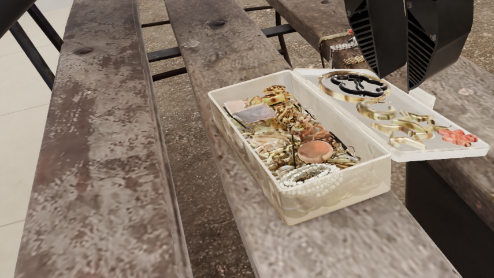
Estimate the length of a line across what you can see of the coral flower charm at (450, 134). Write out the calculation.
Physical size ≈ 2.6 cm
Opposite edges: (436, 131), (476, 141)
Size in pixels = √((476 - 436)² + (141 - 131)²) = 41 px
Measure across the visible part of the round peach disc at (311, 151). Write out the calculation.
Physical size ≈ 2.2 cm
Opposite edges: (298, 151), (332, 151)
Size in pixels = 332 - 298 = 34 px
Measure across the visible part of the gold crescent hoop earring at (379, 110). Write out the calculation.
Physical size ≈ 2.9 cm
Opposite edges: (355, 109), (396, 111)
Size in pixels = √((396 - 355)² + (111 - 109)²) = 41 px
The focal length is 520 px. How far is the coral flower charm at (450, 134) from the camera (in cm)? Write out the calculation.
Distance from the camera = focal length · physical size / size in pixels = 520 · 2.6 / 41 = 33.0 cm
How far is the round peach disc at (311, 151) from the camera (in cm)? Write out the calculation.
Distance from the camera = focal length · physical size / size in pixels = 520 · 2.2 / 34 = 33.6 cm
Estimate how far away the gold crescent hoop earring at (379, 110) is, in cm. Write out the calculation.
Distance from the camera = focal length · physical size / size in pixels = 520 · 2.9 / 41 = 36.8 cm
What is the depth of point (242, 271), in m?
0.93
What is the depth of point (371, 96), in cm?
39.0
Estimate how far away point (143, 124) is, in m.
0.43
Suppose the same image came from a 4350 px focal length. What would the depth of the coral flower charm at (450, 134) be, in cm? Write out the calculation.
Distance from the camera = focal length · physical size / size in pixels = 4350 · 2.6 / 41 = 275.9 cm
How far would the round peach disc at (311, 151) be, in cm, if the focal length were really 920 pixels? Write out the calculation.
Distance from the camera = focal length · physical size / size in pixels = 920 · 2.2 / 34 = 59.5 cm
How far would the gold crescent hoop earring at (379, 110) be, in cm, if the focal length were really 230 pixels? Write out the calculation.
Distance from the camera = focal length · physical size / size in pixels = 230 · 2.9 / 41 = 16.3 cm
